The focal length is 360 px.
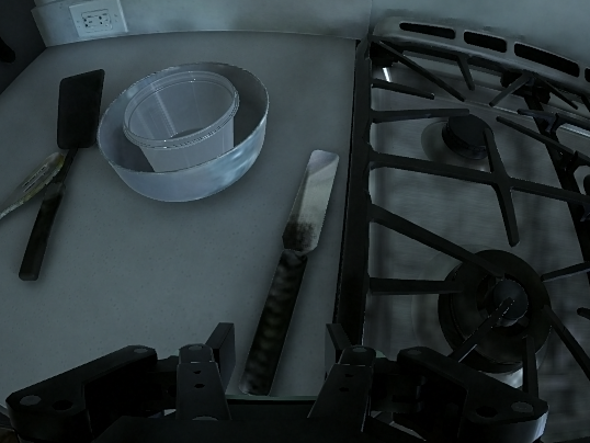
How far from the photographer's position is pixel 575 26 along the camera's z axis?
42.1 centimetres

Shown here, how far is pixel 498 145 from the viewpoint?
448 millimetres

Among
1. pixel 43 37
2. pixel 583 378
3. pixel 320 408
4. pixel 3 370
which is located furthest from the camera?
pixel 43 37

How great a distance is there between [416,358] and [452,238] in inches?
11.27

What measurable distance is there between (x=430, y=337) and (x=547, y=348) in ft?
0.458

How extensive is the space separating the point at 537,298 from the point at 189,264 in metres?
0.329

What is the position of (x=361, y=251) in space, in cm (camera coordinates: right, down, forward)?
(5.1, 2.3, 26.9)

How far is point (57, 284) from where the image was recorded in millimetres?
295

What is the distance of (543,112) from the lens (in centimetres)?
38.5

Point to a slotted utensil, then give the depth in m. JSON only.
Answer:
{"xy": [30, 188], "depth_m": 0.349}

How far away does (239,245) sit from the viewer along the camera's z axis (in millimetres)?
323

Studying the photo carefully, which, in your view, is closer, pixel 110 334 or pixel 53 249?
pixel 110 334

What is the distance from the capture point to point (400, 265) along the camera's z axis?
0.342 metres

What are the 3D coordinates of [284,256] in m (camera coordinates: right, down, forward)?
(-0.009, 0.029, 0.298)

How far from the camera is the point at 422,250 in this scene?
0.351 m

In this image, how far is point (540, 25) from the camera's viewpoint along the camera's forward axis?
0.446 m

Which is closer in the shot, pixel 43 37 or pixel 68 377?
pixel 68 377

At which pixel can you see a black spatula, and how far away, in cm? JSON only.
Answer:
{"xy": [71, 136], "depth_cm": 39.7}

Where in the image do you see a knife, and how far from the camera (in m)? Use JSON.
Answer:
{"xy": [280, 308], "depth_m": 0.272}

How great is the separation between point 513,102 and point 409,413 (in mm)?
551
